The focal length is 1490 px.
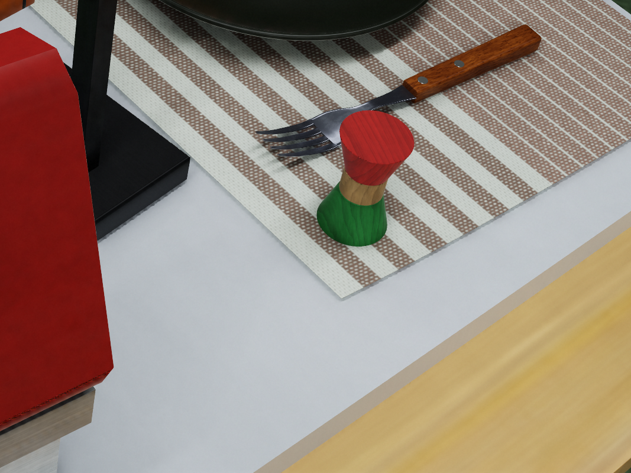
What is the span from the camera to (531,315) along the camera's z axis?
29.46 inches

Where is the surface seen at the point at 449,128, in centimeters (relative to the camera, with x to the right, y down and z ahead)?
(7.2, -5.8, 79.8)

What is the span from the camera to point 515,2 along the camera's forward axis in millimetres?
884

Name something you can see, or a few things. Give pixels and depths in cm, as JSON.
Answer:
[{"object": "hourglass-shaped block", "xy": [374, 143], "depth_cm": 69.2}, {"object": "fork", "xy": [440, 73], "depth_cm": 81.1}]

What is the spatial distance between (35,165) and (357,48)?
39.4 centimetres

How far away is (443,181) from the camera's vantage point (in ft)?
2.52

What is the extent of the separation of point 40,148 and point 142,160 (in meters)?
0.26

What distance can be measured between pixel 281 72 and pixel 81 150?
1.129 ft

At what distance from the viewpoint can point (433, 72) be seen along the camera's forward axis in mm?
811

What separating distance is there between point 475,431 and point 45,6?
328mm

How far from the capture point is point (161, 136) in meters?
0.73

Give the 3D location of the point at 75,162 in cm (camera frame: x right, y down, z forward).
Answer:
(-7.6, -2.3, 46.9)

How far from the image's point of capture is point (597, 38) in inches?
34.44

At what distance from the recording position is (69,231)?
47.9 centimetres

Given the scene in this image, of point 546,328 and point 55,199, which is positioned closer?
point 55,199

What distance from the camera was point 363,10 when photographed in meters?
0.83

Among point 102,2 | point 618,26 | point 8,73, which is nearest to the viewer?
point 8,73

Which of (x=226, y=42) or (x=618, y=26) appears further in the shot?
(x=618, y=26)
